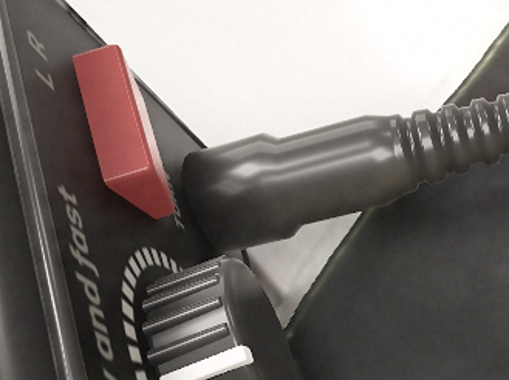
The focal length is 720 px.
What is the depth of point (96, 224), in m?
0.072
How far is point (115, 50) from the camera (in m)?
0.084
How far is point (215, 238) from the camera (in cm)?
10.9
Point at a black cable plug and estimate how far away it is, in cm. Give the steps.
Pixel: (396, 150)
Opposite edges: (361, 116), (386, 205)
Apparent span = √((386 − 361)² + (205 − 116)²) = 92 px
True span ≈ 1.4 cm
Distance = focal length × true span / apparent span = 720 × 1.4 / 92 = 11.0 cm
